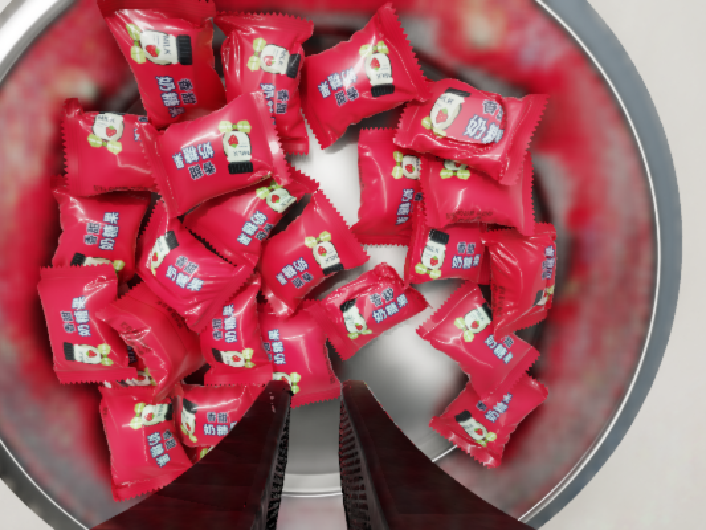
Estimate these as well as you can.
Query: Could you estimate how far the point at (7, 115) is from the camera?
Result: 4.2 in
Query: Tell me: the point at (648, 231) or the point at (391, 387), which is nearer the camera?
Result: the point at (648, 231)
Query: Depth to the red candy at pixel (457, 111), please.
Result: 5.2 in
